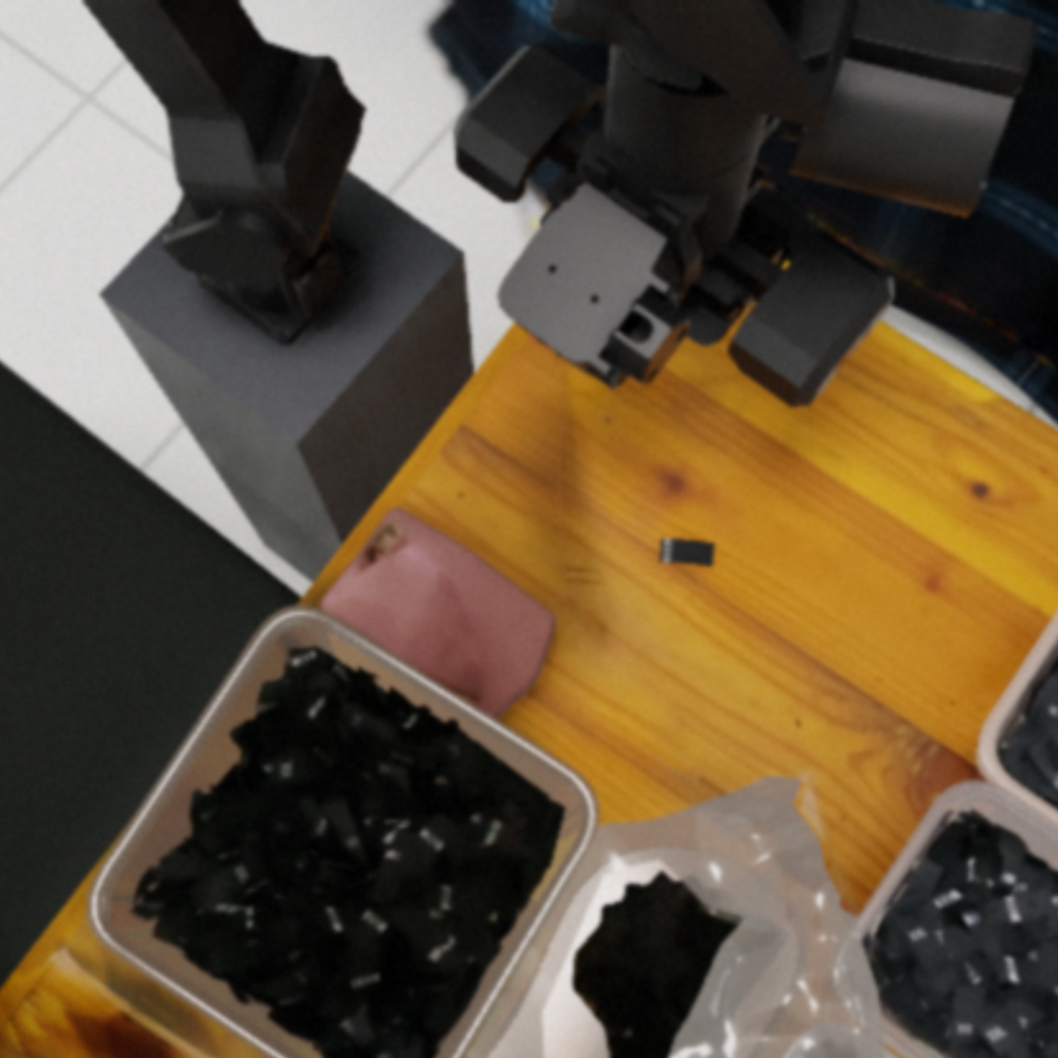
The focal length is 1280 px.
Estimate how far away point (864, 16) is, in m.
0.389
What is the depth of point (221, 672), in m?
0.842
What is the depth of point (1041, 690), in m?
0.610
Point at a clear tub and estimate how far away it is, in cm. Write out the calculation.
Pixel: (198, 769)
Edges: (235, 1034), (457, 694)
Span in pixels = √((457 - 235)² + (1034 - 694)²) = 406 px
Real span ≈ 16.7 cm
Distance = focal length · real span / span in pixels = 1280 · 16.7 / 406 = 52.7 cm
